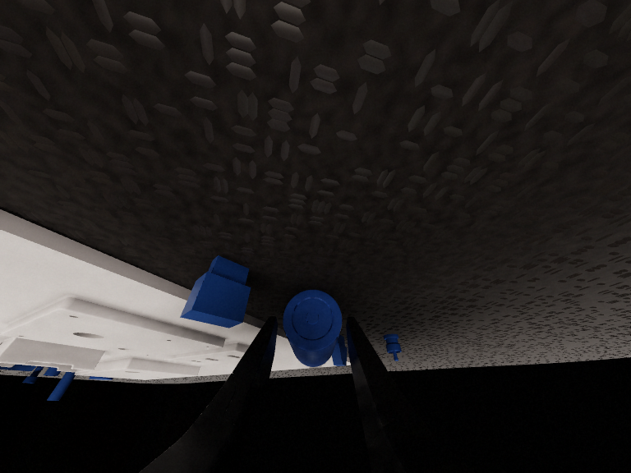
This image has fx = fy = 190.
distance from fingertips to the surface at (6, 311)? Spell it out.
twenty centimetres

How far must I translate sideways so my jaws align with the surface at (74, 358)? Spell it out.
twenty-four centimetres to the left

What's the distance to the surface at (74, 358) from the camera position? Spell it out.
nineteen centimetres

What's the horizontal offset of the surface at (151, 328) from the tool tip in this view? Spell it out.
eleven centimetres to the left

